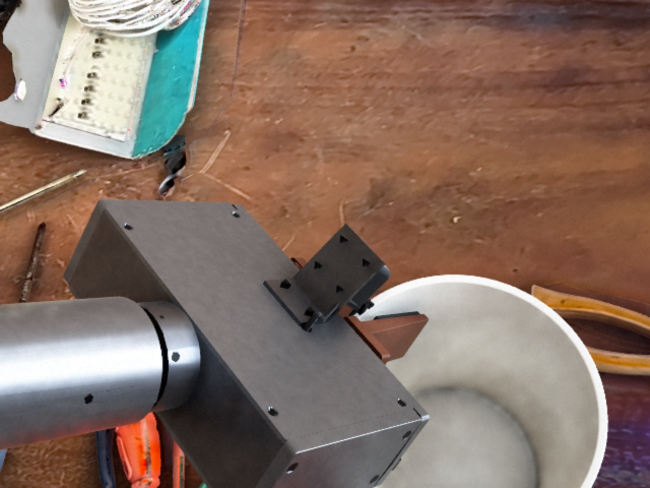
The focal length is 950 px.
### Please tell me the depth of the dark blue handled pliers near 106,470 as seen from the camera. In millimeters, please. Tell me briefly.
About 636 millimetres.

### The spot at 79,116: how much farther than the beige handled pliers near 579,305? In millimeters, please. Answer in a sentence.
The spot at 79,116 is farther by 108 millimetres.

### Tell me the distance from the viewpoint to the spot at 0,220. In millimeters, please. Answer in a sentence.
That's 758 millimetres.

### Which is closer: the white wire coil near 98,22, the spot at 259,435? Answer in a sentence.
The spot at 259,435 is closer.

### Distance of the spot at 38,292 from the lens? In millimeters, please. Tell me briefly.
Looks like 723 millimetres.

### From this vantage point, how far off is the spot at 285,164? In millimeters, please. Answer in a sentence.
I'd estimate 763 millimetres.

